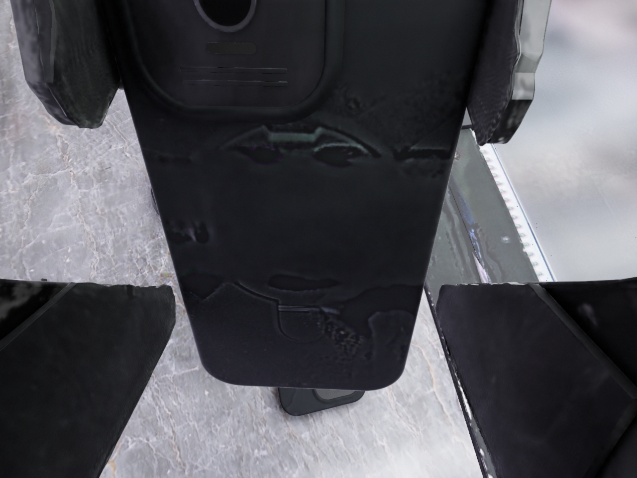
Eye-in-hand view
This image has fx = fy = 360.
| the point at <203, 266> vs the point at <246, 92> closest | the point at <246, 92> |
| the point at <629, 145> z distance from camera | 43.9 centimeters |
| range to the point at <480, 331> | 8.3 centimeters |
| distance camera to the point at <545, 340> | 6.0 centimeters |
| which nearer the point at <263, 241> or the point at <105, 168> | the point at <263, 241> |
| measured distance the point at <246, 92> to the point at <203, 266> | 5.2 centimeters |
